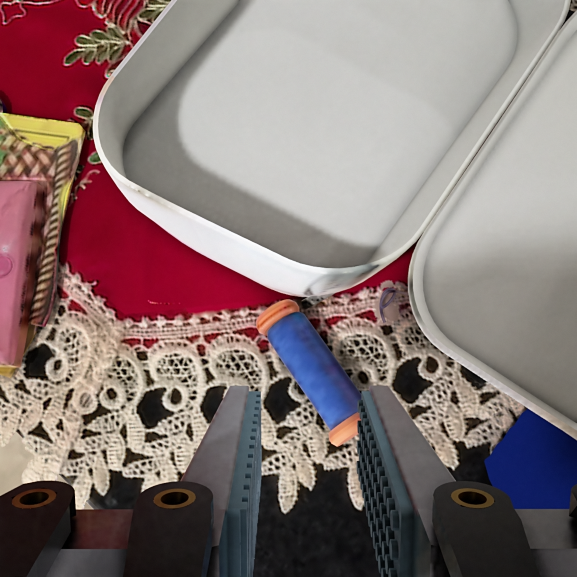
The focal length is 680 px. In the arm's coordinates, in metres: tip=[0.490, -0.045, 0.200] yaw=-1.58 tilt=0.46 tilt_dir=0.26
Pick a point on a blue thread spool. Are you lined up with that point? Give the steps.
Blue thread spool: at (278, 327)
Where the gripper would land: (337, 451)
Offset right in the picture: about -0.021 m
Offset up in the picture: about 0.046 m
Picture right, in the arm's axes = (cos(yaw), sin(yaw)) = (cos(-1.58), sin(-1.58)) = (-0.009, -1.000)
Picture up, in the arm's axes = (-sin(yaw), cos(yaw)) = (1.000, -0.009)
Move = offset right * picture right + offset up * picture up = -0.021 * (-0.009, -1.000) + 0.046 * (1.000, -0.009) = (0.046, 0.021) m
New position = tip + move = (0.490, -0.045) + (0.046, 0.021) = (0.536, -0.024) m
Length of the move = sqrt(0.046^2 + 0.021^2) = 0.051 m
Lined up (within 0.02 m)? 0.051 >= 0.02, so no
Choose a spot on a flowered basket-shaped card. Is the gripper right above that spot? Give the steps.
Flowered basket-shaped card: at (25, 164)
Where the gripper would land: (337, 451)
Offset right in the picture: about -0.140 m
Offset up in the picture: about 0.129 m
Picture right, in the arm's axes = (cos(yaw), sin(yaw)) = (cos(-1.58), sin(-1.58)) = (-0.009, -1.000)
Picture up, in the arm's axes = (-sin(yaw), cos(yaw)) = (1.000, -0.009)
Move = offset right * picture right + offset up * picture up = -0.140 * (-0.009, -1.000) + 0.129 * (1.000, -0.009) = (0.130, 0.139) m
New position = tip + move = (0.490, -0.045) + (0.130, 0.139) = (0.620, 0.094) m
Length of the move = sqrt(0.130^2 + 0.139^2) = 0.190 m
Lined up (within 0.02 m)? 0.190 >= 0.02, so no
